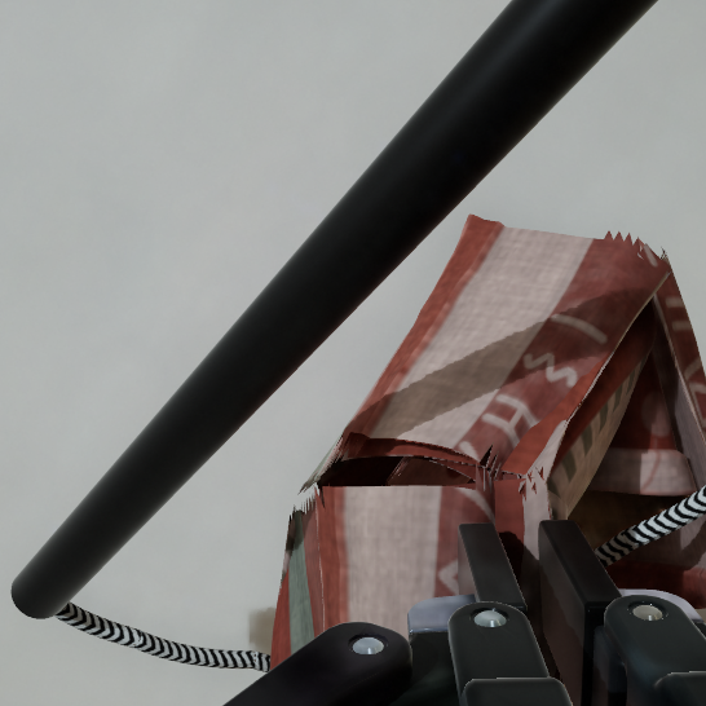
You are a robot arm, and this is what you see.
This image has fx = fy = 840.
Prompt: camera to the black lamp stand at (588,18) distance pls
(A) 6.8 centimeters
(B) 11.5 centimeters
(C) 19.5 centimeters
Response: B

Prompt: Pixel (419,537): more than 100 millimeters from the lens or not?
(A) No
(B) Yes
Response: B

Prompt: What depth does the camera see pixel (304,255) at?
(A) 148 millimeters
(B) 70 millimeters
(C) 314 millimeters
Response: A

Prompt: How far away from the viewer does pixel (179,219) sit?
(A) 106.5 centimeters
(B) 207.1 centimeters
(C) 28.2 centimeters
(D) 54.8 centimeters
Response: C

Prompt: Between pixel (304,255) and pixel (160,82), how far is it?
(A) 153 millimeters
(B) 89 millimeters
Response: A

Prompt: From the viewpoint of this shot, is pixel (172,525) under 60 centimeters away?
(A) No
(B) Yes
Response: B

